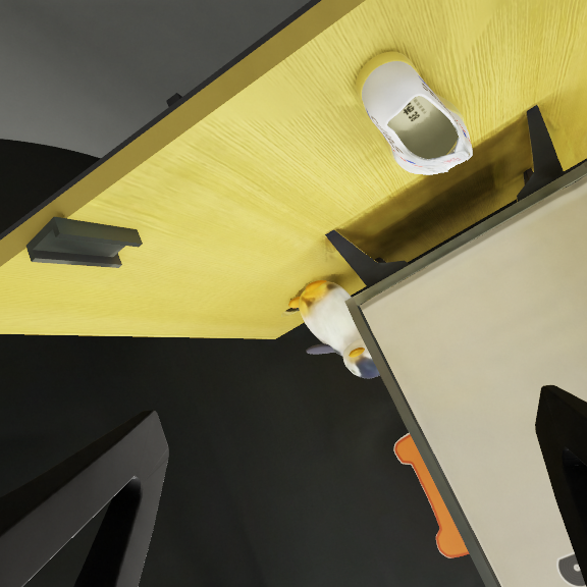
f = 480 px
What forward distance along the gripper's pointing direction separates the fingertips from the spot at (x=419, y=77)? Reply in plain English. Answer: 40.2 cm along the approach axis.
Are you pointing at the spot at (x=380, y=63) closely enough that the miss is under 3 cm? Answer: No
Are you pointing at the spot at (x=419, y=77) closely enough that the miss is under 4 cm? Answer: No
Range to the spot at (x=380, y=63)? Reply in plain English. Answer: Approximately 44.2 cm.
